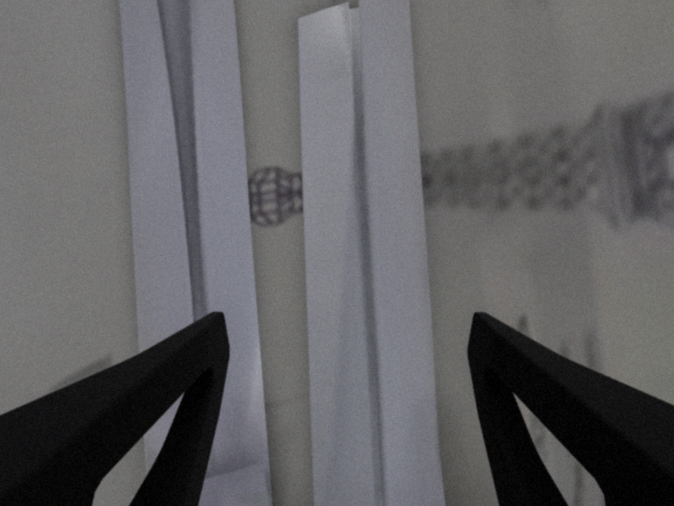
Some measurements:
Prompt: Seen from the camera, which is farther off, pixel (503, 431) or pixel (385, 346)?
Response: pixel (385, 346)

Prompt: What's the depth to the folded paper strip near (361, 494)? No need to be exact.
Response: 17 cm

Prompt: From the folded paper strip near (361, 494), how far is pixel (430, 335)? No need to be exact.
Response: 7 cm

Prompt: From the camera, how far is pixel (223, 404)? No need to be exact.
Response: 17 cm

